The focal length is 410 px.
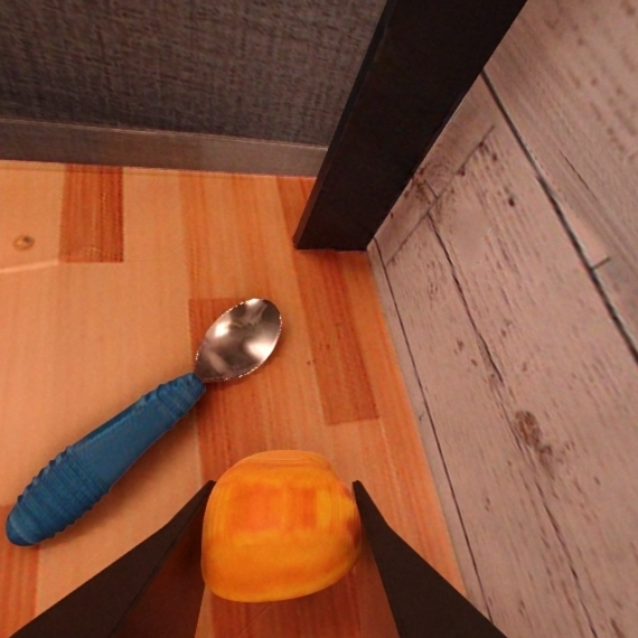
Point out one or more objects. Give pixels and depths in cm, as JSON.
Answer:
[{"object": "orange toy pumpkin", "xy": [250, 546], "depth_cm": 9.8}, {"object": "spoon", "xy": [68, 502], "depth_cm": 15.0}]

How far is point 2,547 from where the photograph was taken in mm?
150

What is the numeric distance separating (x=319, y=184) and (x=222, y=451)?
0.443ft

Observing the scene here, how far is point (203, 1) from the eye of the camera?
19.6 cm

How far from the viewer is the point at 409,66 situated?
0.148 m

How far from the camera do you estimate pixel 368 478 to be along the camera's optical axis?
19.8cm

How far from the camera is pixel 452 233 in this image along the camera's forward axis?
0.591ft

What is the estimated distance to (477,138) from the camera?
6.39 inches

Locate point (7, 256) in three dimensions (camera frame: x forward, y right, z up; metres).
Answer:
(0.198, -0.152, 0.030)

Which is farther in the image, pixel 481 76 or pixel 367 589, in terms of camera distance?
pixel 481 76

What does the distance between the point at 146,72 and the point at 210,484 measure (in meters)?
0.216

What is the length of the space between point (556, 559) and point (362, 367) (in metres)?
0.115

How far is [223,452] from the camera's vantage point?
185mm

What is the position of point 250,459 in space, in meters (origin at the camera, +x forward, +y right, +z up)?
(0.129, -0.022, -0.044)

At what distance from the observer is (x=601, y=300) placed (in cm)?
11.9

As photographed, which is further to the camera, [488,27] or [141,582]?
[488,27]

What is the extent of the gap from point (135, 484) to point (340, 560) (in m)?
0.107

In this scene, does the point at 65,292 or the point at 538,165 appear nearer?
the point at 538,165
